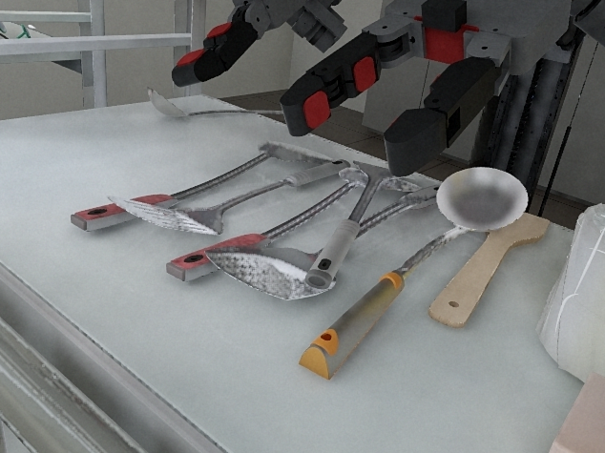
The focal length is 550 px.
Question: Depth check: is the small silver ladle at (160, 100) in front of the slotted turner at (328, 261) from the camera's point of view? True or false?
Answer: false

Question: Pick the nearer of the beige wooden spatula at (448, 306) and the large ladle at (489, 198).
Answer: the beige wooden spatula

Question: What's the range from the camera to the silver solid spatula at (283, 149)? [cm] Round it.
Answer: 68 cm

